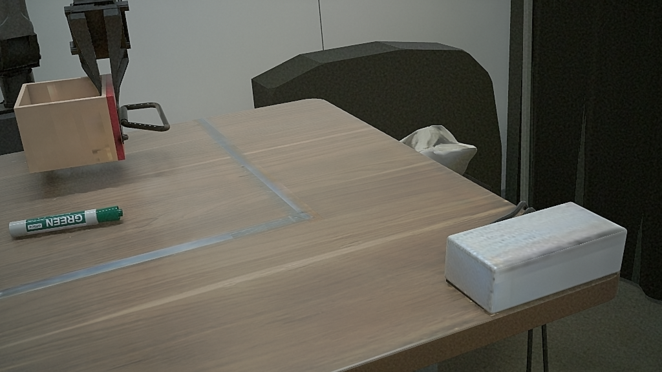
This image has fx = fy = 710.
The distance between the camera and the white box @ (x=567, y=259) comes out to 0.599 meters.
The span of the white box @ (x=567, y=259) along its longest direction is 0.162 meters.
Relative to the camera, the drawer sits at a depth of 0.910 meters.
